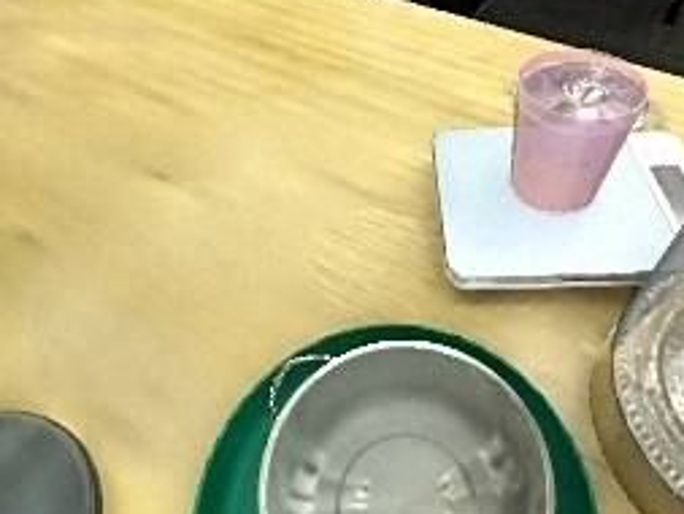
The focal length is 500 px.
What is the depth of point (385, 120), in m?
0.46
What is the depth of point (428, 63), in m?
0.52
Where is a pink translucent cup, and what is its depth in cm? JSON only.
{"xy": [569, 90], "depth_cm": 33.7}
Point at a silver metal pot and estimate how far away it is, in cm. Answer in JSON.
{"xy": [412, 434], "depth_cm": 27.0}
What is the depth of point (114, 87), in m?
0.51
